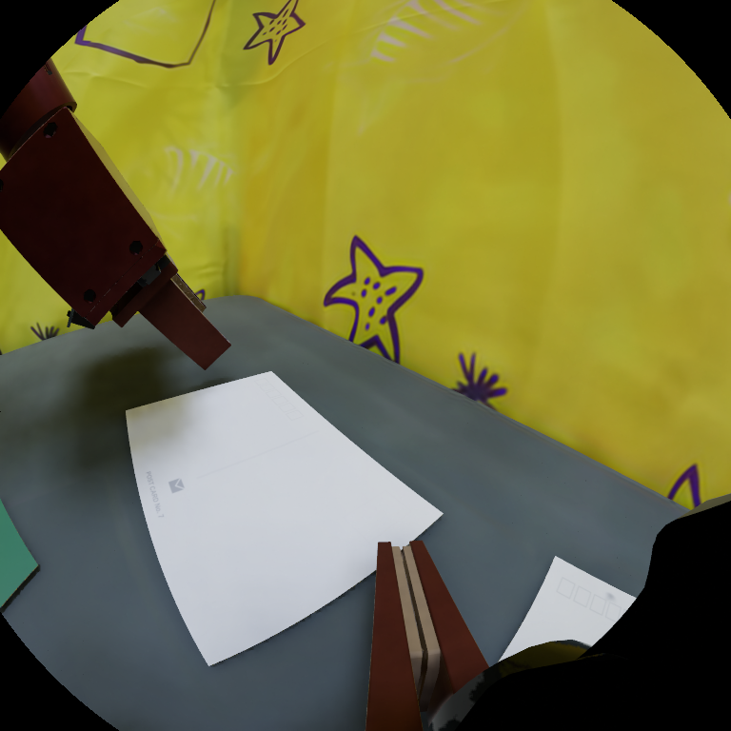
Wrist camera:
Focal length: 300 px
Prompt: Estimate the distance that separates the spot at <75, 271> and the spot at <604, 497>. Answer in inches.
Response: 9.9 inches

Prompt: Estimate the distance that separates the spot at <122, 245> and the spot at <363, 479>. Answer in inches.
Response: 5.2 inches

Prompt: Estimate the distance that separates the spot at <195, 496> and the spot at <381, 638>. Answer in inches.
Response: 3.7 inches

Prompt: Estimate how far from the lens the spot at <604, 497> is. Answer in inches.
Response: 4.4 inches

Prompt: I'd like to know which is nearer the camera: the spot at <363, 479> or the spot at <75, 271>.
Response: the spot at <75, 271>

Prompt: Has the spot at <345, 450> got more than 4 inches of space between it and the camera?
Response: yes

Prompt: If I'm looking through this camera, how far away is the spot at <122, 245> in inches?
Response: 3.1 inches

